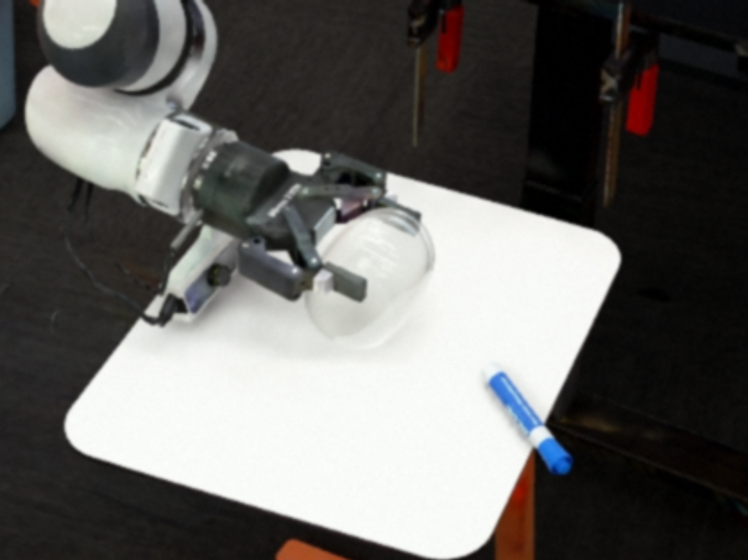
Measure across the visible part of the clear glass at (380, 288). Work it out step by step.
Physical size ≈ 8.6 cm
Edges: (333, 240), (408, 316)
Size in the image = √((408 − 333)² + (316 − 240)²) = 107 px
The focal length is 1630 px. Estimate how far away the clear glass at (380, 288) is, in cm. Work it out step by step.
Depth = focal length × physical size ÷ size in the image = 1630 × 8.6 ÷ 107 = 131.0 cm
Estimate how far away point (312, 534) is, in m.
2.025
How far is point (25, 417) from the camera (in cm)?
218.9
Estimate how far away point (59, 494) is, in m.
2.089
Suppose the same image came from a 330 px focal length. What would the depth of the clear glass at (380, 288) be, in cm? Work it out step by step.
Depth = focal length × physical size ÷ size in the image = 330 × 8.6 ÷ 107 = 26.5 cm
